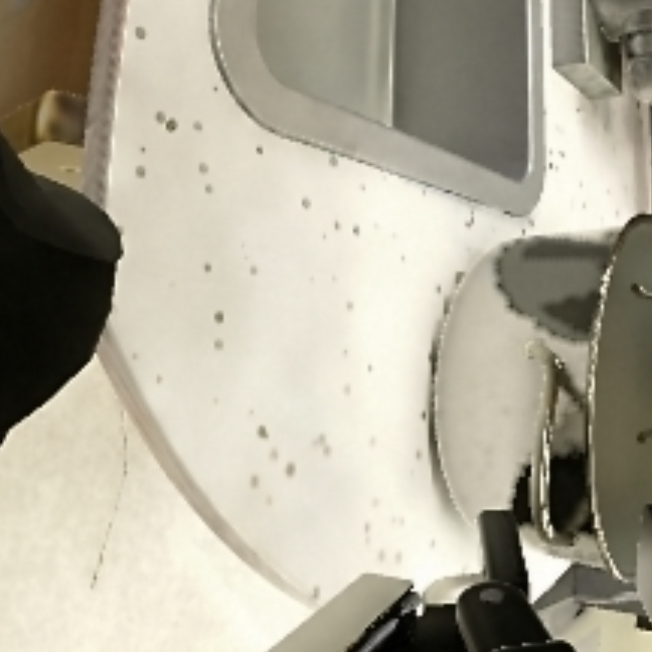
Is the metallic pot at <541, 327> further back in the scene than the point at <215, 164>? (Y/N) Y
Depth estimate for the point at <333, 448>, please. 21.4 centimeters
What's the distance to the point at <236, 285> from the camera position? 18.7 centimeters
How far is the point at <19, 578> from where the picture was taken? 70.8 centimeters
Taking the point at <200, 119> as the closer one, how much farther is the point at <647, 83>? 14.1 centimeters
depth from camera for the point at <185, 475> 17.6 centimeters
